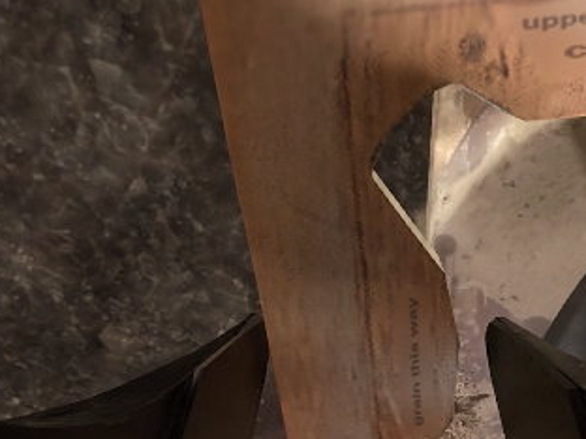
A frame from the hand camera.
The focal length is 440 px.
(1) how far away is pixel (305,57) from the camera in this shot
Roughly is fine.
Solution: 11 centimeters
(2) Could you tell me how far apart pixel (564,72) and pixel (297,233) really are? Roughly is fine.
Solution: 8 centimeters
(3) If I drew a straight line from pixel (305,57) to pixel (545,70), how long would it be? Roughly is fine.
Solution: 6 centimeters
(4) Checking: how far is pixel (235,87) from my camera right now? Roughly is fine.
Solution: 11 centimeters
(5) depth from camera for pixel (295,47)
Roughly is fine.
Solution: 11 centimeters
